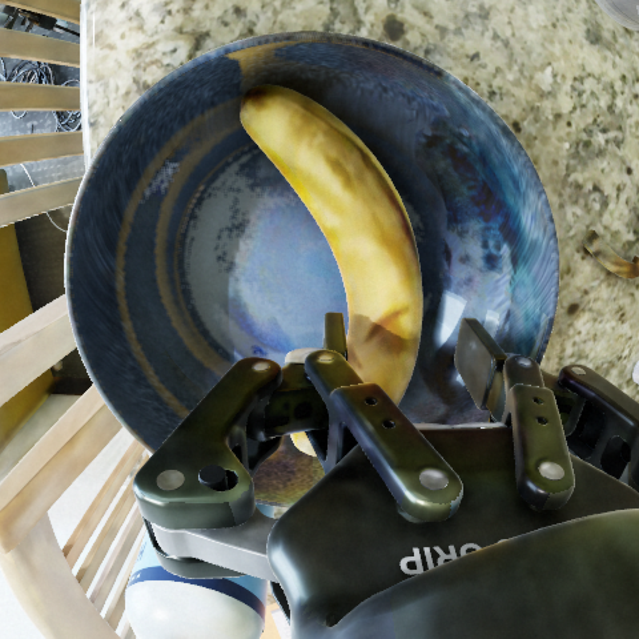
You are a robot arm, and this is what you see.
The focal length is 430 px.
The TCP reaches pixel (59, 143) after a tool-frame translation of 0.265 m to the left, 0.100 m up and 0.193 m forward.
Horizontally, pixel (489, 302) is offset from the gripper to the right.
Relative to where the gripper currently aims, pixel (56, 461) lies 0.243 m to the left and 0.134 m down.
The axial distance from the jaws to pixel (489, 302) is 0.014 m.
Pixel (56, 461) lies ahead of the gripper tips, along the gripper axis, by 0.059 m.
